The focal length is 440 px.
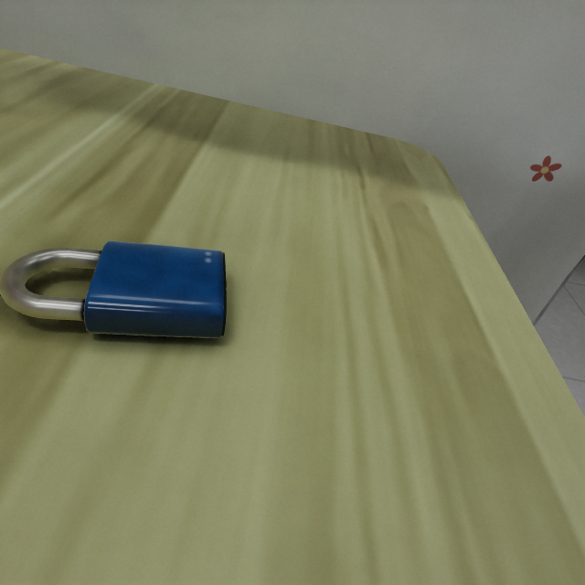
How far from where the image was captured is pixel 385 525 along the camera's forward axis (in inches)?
3.72

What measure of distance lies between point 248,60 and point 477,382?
301 millimetres

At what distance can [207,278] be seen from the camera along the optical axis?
0.416 ft

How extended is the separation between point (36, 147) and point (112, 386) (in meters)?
0.148

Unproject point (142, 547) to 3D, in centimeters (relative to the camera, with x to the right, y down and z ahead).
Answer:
(-2.8, 4.8, 8.2)

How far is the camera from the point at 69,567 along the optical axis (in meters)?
0.077

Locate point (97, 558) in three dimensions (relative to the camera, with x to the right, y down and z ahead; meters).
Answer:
(-0.035, 0.048, 0.079)

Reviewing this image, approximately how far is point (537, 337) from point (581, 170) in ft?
0.925

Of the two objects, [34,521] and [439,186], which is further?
[439,186]

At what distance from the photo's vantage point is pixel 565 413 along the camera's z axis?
0.133m

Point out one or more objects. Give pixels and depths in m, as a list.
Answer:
- blue padlock [163, 282]: 0.121 m

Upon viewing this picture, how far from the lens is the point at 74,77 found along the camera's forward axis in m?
0.291

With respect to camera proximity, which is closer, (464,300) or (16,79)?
(464,300)

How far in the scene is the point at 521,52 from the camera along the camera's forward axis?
32.0 cm

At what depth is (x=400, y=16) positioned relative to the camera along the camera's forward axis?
310 mm

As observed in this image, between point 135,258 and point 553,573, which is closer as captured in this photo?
point 553,573

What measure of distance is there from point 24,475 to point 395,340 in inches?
4.19

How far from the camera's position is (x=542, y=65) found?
32.5cm
